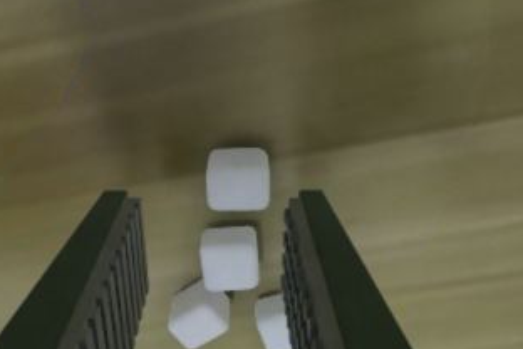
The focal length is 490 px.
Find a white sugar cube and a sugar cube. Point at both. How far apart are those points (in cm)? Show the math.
White sugar cube: pixel (242, 180), depth ≈ 12.2 cm
Sugar cube: pixel (233, 244), depth ≈ 13.6 cm
Offset in the image plane ≈ 1.7 cm
Depth offset = 13.6 - 12.2 = 1.4 cm
Total distance = √(offset in the image plane² + depth offset²) = √(1.7² + 1.4²) = 2.2 cm
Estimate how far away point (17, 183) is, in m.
0.143
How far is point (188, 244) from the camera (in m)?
0.151
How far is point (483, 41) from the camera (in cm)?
12.1
